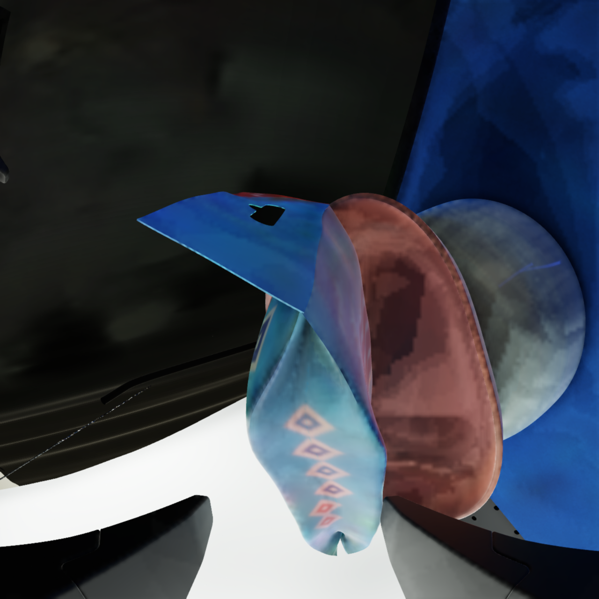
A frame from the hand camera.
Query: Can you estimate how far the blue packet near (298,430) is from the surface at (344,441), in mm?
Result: 11 mm
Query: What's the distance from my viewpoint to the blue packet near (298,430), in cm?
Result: 6.8 cm
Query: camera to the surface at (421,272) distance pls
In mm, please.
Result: 108 mm
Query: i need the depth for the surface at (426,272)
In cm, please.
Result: 10.6 cm
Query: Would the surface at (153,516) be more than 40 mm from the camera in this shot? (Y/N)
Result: Y
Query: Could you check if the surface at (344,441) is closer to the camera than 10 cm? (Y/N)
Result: Y
